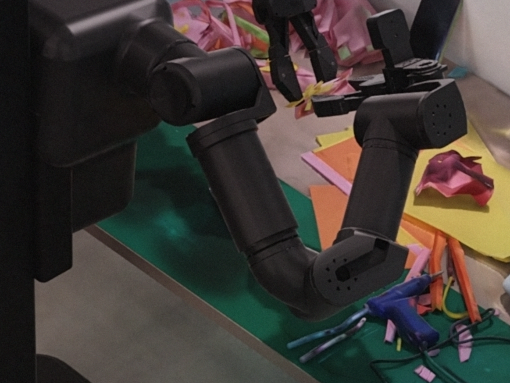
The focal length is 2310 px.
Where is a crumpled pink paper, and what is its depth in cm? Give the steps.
Position in the image: (480, 186)
Edge pixels: (424, 170), (493, 182)
Size in pixels = sqrt((493 - 424)**2 + (182 - 170)**2) = 70 px
Real size ~ 10.7 cm
Distance from the camera = focal length * real size / size in pixels = 2310 * 10.7 / 70 = 353.1 cm
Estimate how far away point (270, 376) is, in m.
4.328
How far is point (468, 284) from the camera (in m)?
3.393
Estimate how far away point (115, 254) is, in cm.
458.0
